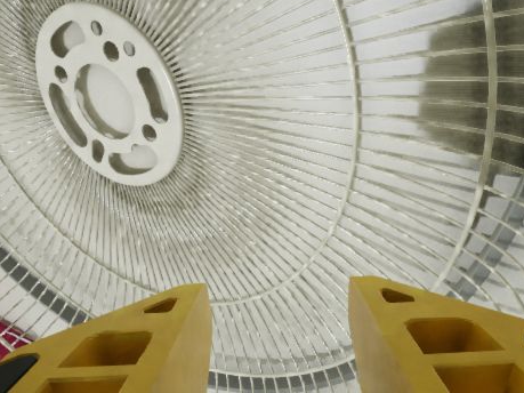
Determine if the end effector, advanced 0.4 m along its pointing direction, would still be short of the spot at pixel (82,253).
no
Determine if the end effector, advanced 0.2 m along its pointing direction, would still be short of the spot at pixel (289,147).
no
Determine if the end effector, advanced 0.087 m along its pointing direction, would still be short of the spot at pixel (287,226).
yes
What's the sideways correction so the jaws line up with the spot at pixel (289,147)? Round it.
0.01 m right
